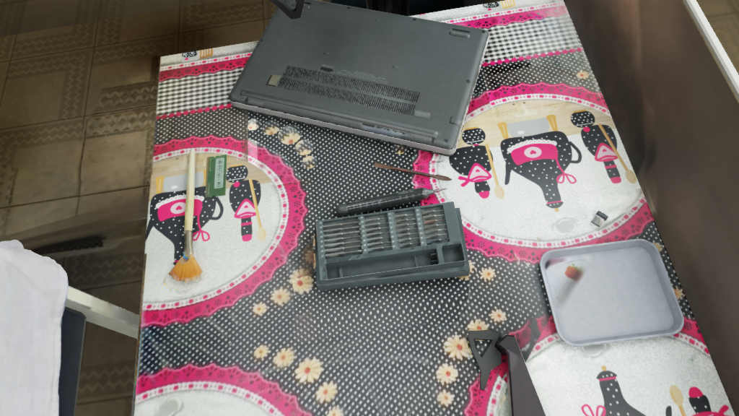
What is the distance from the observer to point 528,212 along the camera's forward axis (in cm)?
72.4

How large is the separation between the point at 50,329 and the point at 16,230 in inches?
46.54

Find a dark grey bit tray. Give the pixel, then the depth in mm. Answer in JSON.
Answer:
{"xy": [390, 253], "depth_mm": 666}

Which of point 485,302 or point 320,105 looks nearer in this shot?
point 485,302

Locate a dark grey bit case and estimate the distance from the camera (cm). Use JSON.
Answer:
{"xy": [387, 280], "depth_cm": 68.2}

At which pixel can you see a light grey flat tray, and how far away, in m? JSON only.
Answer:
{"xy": [618, 283], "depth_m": 0.667}

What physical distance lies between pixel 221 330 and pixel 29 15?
6.657 feet

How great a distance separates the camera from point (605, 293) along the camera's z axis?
26.11 inches

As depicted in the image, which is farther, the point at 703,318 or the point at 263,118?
the point at 263,118

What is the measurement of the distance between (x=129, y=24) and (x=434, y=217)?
1802 mm

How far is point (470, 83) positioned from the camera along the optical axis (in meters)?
0.800

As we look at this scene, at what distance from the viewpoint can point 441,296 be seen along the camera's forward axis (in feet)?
2.240

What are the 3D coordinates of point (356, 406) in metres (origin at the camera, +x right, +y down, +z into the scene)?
(-0.015, 0.234, 0.633)

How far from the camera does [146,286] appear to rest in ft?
2.379

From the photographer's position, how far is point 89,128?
1.814 metres

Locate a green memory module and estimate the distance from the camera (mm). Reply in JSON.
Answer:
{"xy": [216, 168], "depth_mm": 798}

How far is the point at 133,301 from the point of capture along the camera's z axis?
4.981 ft

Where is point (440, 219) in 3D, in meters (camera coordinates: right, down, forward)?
(0.091, 0.014, 0.686)

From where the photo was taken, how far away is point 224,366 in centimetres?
66.7

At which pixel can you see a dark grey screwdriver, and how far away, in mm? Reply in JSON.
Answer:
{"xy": [419, 193], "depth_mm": 732}

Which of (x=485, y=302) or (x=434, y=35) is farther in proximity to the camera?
(x=434, y=35)

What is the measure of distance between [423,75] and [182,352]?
0.517m
